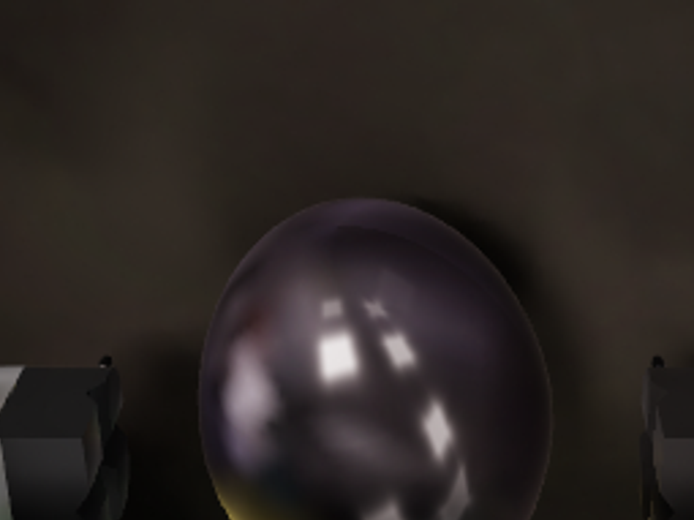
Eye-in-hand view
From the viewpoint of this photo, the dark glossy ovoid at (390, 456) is 15.2 cm away.
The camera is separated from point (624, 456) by 19.7 cm.
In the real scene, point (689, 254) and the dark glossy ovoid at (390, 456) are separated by 4.8 cm, point to point.
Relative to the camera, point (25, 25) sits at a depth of 17.7 cm.
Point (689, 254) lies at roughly 17.7 cm from the camera.
